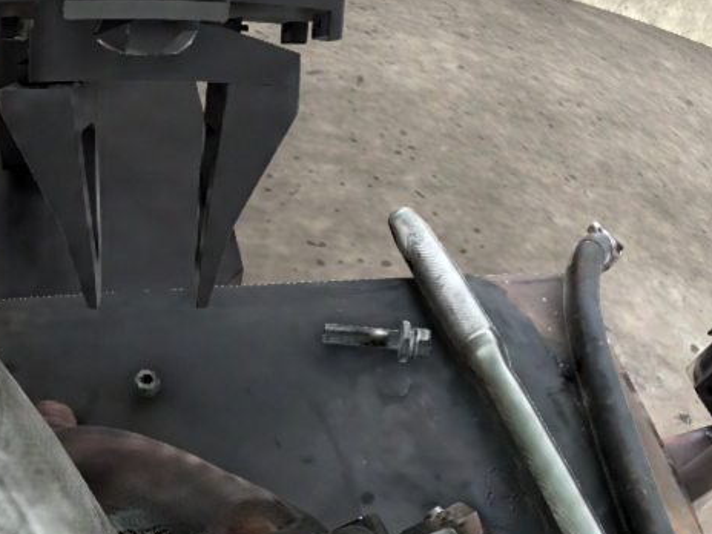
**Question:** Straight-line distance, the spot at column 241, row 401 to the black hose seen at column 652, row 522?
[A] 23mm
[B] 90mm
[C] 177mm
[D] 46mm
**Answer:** C

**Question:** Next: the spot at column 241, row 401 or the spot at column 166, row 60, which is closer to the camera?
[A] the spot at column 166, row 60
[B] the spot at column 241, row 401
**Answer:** A

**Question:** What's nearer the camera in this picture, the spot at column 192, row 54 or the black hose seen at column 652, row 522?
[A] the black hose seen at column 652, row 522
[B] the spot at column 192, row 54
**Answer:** B

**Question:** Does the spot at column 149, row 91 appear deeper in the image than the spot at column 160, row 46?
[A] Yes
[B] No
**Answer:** A

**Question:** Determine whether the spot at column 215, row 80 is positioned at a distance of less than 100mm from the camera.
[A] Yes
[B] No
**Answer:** B

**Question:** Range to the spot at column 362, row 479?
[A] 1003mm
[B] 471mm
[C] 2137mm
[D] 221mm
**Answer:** D

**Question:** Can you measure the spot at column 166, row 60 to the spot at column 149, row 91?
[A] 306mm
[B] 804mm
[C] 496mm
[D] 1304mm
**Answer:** B

